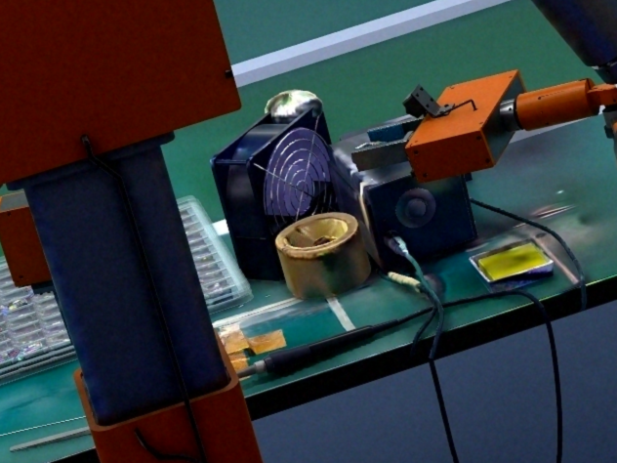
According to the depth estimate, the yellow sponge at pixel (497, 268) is 2.4m from the camera.
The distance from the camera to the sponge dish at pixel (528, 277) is 2.4m.
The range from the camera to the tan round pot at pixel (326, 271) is 2.5m.
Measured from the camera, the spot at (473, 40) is 3.2m away.
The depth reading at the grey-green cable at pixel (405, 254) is 2.5m.
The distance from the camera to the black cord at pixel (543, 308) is 2.4m.
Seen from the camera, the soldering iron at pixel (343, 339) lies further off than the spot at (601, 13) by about 0.4m.
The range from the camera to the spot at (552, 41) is 3.1m.
